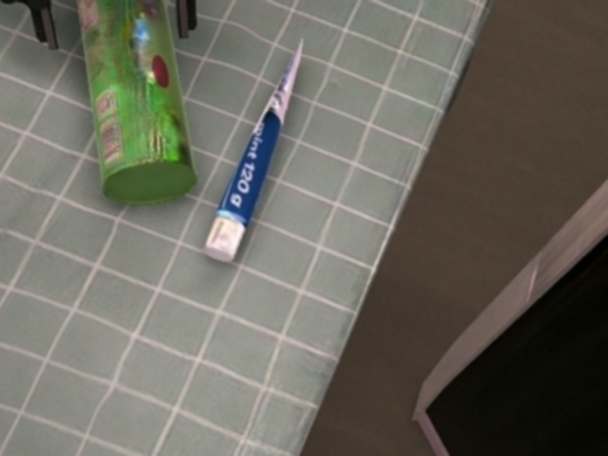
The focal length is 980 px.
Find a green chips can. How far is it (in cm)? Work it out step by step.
Position in the image: (128, 144)
Endpoints: (92, 105), (181, 93)
Size in the image = sqrt((181 - 92)^2 + (105 - 93)^2) = 90 px
Physical size: about 6.5 cm
Depth = focal length * physical size / size in the image = 980 * 6.5 / 90 = 70.8 cm
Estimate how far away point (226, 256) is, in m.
0.713
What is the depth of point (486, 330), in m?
1.119
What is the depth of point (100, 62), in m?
0.709
